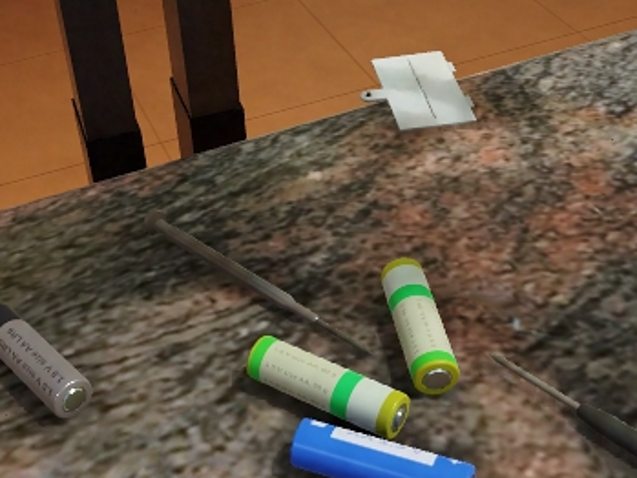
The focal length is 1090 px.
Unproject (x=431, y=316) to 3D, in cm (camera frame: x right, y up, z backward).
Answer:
(3.5, -2.4, -34.1)

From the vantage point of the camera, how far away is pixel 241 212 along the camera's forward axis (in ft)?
1.338

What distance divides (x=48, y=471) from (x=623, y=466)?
164 mm

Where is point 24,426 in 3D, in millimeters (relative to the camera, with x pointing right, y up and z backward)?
(-90, -58, -328)

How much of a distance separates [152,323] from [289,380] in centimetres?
6.1

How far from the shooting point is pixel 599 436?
32.0cm

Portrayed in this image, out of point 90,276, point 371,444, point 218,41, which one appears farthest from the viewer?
point 218,41

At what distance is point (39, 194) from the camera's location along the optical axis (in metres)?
1.907

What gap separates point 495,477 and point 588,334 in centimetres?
6.6

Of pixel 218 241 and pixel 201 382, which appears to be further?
pixel 218 241

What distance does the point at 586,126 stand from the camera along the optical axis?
0.443 metres

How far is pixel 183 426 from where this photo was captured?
1.071 ft

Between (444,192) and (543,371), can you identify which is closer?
(543,371)

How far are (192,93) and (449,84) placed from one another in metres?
0.508

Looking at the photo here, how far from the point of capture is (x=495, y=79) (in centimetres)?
47.4

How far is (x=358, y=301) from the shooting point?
1.205 ft

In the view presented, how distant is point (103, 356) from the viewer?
35.0 centimetres

